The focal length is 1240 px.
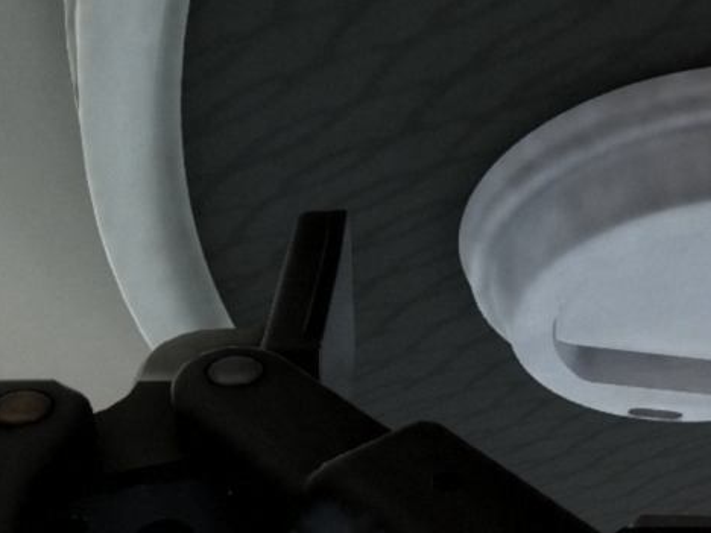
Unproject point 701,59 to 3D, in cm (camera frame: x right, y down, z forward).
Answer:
(5.2, -3.1, 18.5)

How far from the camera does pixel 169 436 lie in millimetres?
116

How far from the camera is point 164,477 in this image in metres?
0.11

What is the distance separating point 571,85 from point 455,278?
57 mm

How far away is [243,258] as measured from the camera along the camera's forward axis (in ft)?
0.77

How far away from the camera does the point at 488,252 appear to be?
21.6cm

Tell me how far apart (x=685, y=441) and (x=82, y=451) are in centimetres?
21.2

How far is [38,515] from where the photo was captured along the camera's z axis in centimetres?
10.1

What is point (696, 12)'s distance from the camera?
177 mm

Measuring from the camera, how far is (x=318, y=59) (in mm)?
189

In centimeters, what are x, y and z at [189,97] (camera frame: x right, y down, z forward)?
(-2.6, -2.7, 19.7)

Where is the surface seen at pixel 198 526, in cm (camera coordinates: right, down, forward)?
(-1.4, 2.4, 11.4)

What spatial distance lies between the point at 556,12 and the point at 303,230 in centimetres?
5.7

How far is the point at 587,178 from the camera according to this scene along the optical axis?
0.19 meters

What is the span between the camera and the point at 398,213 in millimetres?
220

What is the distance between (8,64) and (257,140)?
0.06m

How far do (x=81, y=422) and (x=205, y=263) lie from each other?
127 mm
